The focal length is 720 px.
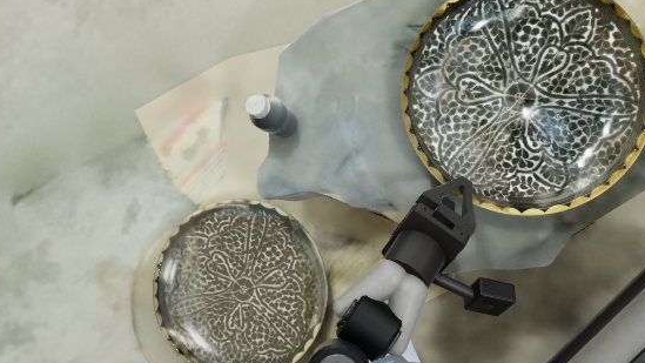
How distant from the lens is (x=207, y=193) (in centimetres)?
119.1

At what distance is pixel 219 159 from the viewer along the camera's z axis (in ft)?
3.93

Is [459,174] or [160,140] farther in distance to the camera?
[160,140]

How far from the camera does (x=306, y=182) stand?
94.2cm

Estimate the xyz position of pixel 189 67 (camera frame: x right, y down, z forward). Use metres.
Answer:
(-0.230, -0.197, 1.238)

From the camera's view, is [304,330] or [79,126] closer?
[304,330]

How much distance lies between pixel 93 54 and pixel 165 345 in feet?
1.75

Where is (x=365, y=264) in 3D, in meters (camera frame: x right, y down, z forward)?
(0.067, 0.129, 1.123)

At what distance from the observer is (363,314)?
0.73 m

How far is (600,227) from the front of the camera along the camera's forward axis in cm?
107.2

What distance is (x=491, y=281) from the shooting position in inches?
30.26

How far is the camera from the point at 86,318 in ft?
3.93

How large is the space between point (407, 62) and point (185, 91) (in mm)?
505

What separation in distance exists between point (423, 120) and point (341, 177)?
0.436 ft

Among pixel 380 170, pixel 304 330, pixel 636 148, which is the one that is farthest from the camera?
pixel 304 330

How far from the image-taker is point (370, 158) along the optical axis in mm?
908

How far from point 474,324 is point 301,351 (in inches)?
10.17
